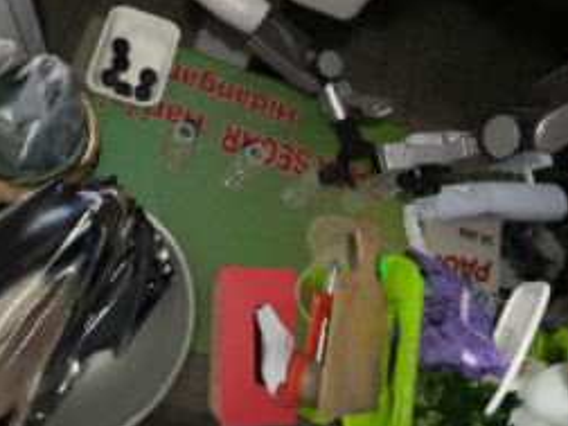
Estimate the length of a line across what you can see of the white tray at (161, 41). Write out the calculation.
Actual span ≈ 16.1 cm
Edge pixels: (97, 46), (168, 70)
Apparent span = √((168 − 97)² + (70 − 46)²) = 75 px
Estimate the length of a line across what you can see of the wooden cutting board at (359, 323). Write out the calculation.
Actual span ≈ 26.9 cm
Edge pixels: (346, 416), (374, 223)
Apparent span = √((374 − 346)² + (416 − 223)²) = 195 px
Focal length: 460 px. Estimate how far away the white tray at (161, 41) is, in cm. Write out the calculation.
Depth = focal length × actual span ÷ apparent span = 460 × 16.1 ÷ 75 = 98.7 cm
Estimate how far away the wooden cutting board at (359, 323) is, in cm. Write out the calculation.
Depth = focal length × actual span ÷ apparent span = 460 × 26.9 ÷ 195 = 63.5 cm
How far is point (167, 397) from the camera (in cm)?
88.2
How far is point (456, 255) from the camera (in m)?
1.13
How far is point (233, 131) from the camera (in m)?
1.07
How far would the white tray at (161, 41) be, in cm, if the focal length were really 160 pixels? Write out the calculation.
Depth = focal length × actual span ÷ apparent span = 160 × 16.1 ÷ 75 = 34.3 cm
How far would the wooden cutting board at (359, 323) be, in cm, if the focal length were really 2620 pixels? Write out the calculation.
Depth = focal length × actual span ÷ apparent span = 2620 × 26.9 ÷ 195 = 361.4 cm
